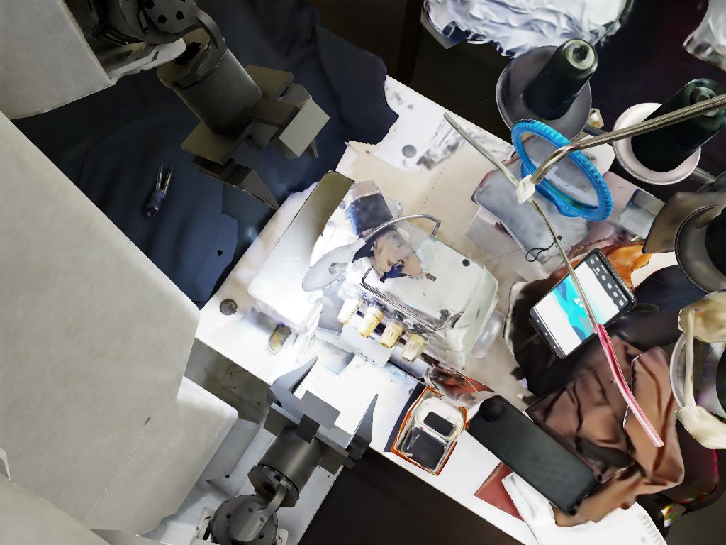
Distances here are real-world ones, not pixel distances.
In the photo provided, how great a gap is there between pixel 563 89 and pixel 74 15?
0.46m

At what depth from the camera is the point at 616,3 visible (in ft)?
3.70

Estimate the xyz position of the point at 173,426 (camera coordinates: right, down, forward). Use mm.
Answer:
(-160, 130, 549)

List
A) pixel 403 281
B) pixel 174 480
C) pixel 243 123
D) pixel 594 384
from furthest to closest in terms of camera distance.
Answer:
pixel 594 384 > pixel 403 281 > pixel 174 480 > pixel 243 123

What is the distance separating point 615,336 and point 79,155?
777mm

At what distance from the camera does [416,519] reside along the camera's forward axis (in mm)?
1551

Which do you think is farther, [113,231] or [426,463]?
[426,463]

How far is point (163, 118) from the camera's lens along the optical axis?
946 mm

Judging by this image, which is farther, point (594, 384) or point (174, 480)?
point (594, 384)

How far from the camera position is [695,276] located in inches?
25.67

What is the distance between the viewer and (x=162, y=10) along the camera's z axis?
0.47 metres

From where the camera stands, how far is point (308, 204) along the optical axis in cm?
86.5

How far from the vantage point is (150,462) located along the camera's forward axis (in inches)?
21.43

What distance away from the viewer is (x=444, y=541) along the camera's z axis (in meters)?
1.54

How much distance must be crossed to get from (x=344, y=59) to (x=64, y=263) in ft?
2.75

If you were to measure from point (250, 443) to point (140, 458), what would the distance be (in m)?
0.87

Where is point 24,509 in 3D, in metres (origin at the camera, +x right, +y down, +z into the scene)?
(-0.068, 0.048, 0.132)
